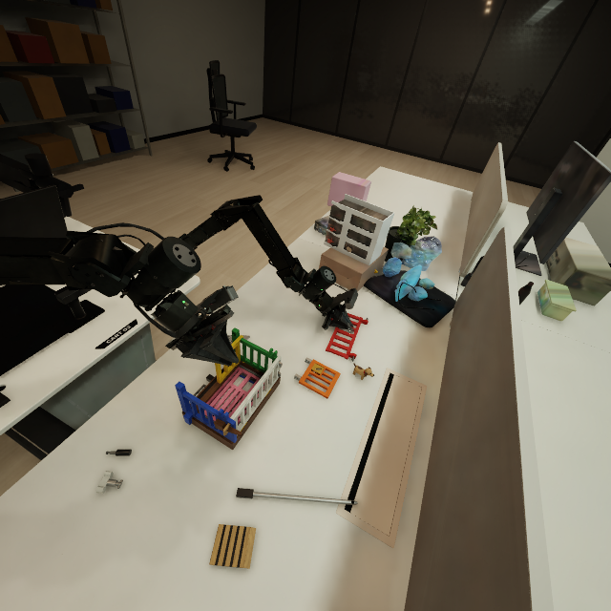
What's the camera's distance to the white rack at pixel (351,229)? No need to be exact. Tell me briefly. Depth: 1.04 metres.
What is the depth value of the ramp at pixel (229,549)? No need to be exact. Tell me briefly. Its depth is about 0.51 metres.
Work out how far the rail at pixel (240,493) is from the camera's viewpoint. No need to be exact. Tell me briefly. The camera is 0.57 metres from the rail at pixel (240,493).
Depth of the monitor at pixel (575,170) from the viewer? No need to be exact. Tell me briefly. Maybe 1.19 metres.
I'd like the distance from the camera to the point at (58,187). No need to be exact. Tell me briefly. Maybe 1.02 metres.
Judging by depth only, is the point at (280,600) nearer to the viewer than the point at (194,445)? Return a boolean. True
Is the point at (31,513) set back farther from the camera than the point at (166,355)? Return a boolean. False
